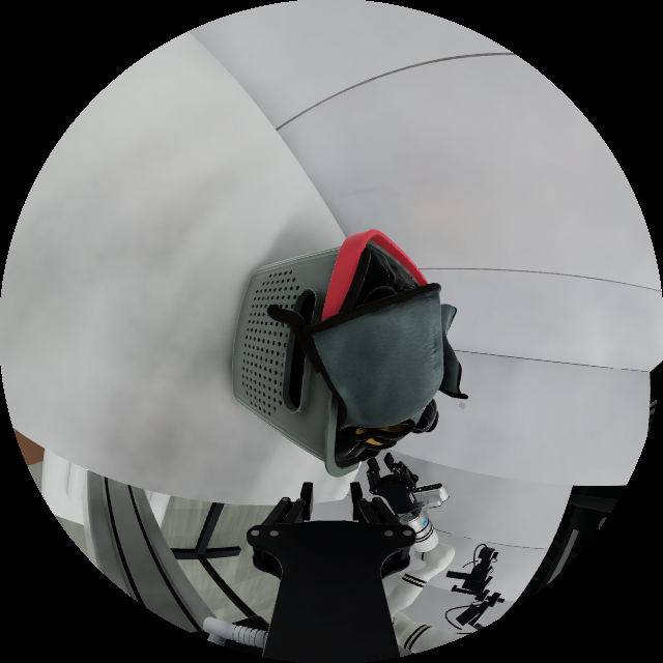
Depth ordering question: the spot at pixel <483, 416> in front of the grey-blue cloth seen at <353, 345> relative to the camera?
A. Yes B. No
B
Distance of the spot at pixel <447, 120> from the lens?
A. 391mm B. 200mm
B
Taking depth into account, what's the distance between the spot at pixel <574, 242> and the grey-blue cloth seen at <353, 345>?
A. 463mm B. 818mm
A
